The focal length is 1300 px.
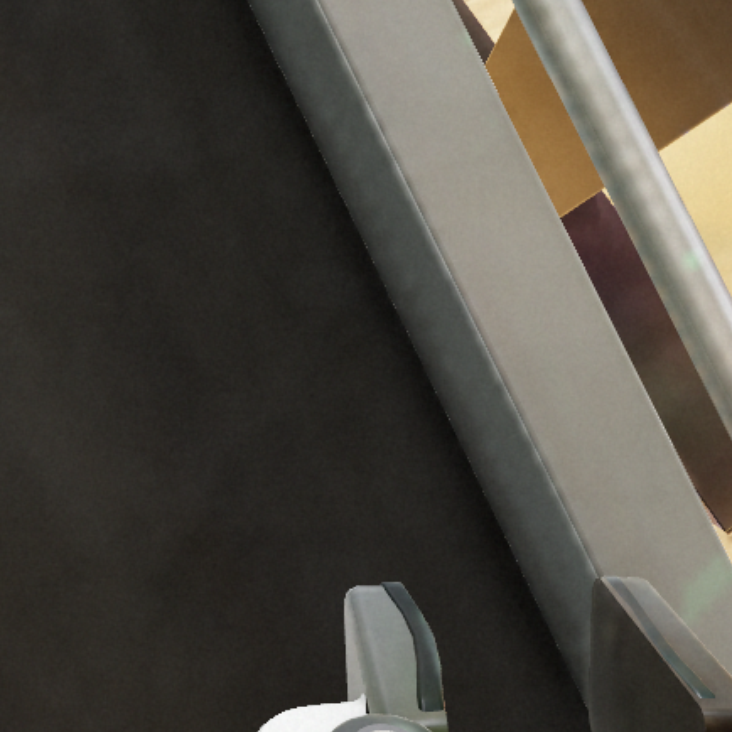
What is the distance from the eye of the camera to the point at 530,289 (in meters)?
0.25

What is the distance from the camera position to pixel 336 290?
1.263ft

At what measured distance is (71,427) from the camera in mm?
381

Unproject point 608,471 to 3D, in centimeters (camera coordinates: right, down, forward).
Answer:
(4.4, 1.9, 24.7)

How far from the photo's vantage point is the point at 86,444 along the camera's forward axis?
38.1 cm

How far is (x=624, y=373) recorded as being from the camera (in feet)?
0.81

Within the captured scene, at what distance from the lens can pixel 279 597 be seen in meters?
0.38

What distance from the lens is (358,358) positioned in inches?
15.14

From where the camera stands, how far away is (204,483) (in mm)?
382

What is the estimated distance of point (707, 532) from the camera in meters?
0.25
